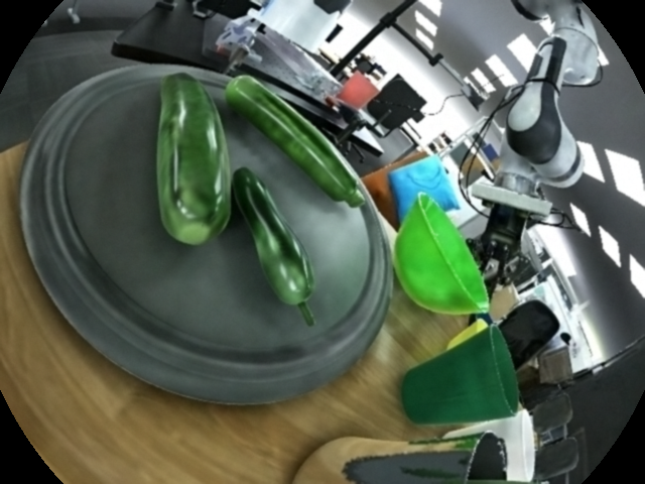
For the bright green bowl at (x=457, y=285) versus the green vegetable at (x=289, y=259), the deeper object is the bright green bowl.
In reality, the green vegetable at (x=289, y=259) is 2.4 cm wide.
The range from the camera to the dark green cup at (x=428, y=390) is 14.3 cm.
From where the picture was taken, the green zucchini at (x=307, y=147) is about 21.7 cm away.
